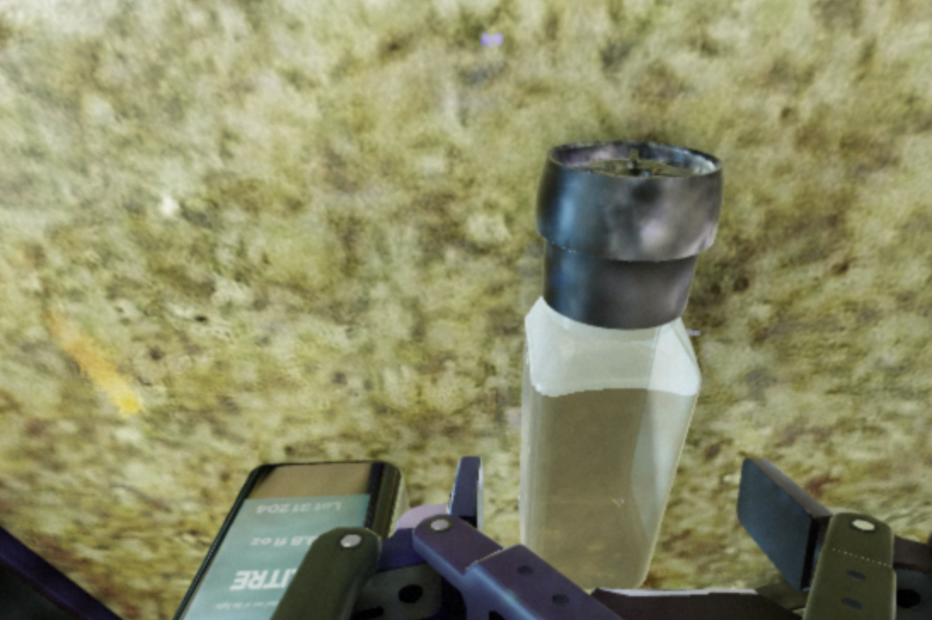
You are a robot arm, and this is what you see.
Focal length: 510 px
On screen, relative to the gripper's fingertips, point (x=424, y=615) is lower.
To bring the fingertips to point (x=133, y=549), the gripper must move 24 cm to the left, 9 cm down and 8 cm forward.
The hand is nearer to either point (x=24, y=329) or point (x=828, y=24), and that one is point (x=828, y=24).
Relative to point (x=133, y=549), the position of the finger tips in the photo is higher.
